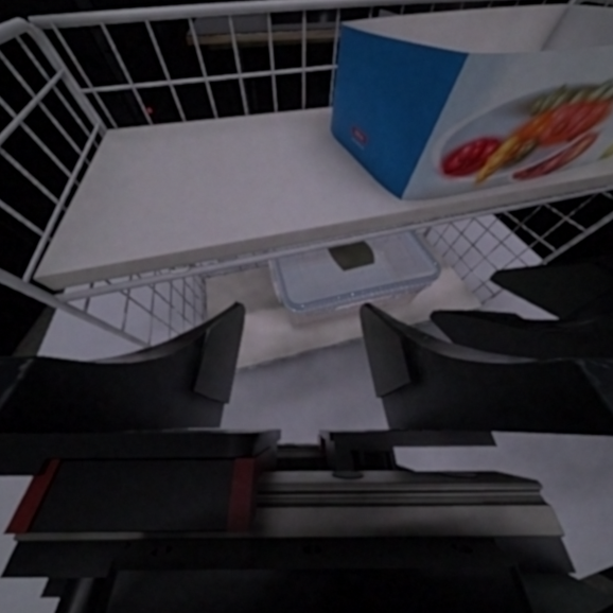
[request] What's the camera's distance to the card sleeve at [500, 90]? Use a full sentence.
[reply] The card sleeve at [500, 90] lies at roughly 3.1in from the camera.
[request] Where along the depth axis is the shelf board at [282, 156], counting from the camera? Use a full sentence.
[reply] In this image, the depth of the shelf board at [282, 156] is roughly 5.4in.
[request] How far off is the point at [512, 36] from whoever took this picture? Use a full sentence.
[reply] Seen from the camera, the point at [512, 36] lies at a depth of 6.3in.
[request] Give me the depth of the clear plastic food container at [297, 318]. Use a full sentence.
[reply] The estimated depth of the clear plastic food container at [297, 318] from the camera is 9.4in.
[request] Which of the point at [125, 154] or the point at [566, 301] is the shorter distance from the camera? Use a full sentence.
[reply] Of the point at [125, 154] and the point at [566, 301], the camera is closer to the point at [125, 154].
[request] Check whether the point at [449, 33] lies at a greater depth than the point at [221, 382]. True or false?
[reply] True.
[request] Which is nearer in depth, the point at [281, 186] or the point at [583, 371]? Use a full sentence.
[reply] In the comparison between the point at [281, 186] and the point at [583, 371], the closer to the camera is the point at [583, 371].
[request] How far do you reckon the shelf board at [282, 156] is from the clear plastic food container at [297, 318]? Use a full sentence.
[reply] The clear plastic food container at [297, 318] lies at a distance from the shelf board at [282, 156] of about 6.1in.
